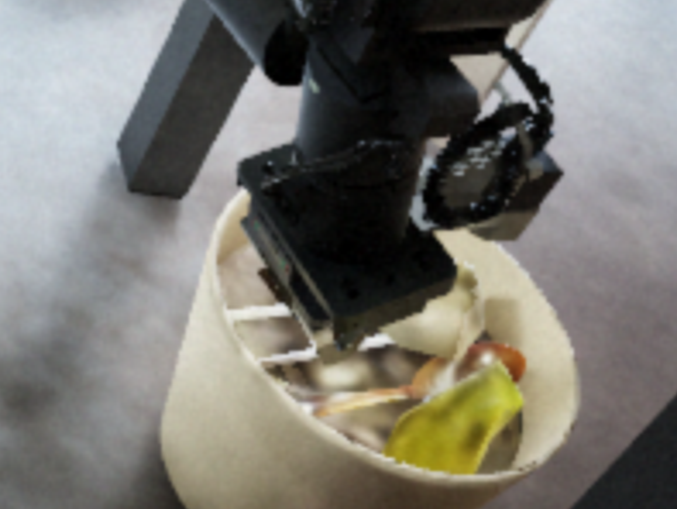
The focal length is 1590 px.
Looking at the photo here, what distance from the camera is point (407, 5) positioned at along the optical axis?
615 millimetres

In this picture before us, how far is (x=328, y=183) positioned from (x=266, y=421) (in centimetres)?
14.5

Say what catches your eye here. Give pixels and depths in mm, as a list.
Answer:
- waste bin (280, 452): 786 mm

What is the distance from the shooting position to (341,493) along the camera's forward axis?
789 millimetres

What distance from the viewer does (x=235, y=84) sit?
0.986m

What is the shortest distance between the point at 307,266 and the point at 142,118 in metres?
0.324

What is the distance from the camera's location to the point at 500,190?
2.462ft

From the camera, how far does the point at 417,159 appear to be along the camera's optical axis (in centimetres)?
69.3

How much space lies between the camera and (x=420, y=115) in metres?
0.644

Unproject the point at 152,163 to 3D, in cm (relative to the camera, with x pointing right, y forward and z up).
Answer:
(-11.9, 101.8, 5.9)

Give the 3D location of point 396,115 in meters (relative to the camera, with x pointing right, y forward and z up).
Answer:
(0.023, 0.654, 0.057)

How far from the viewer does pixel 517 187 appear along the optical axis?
2.538ft

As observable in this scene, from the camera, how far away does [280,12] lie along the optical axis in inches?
26.86

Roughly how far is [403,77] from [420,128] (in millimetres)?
22
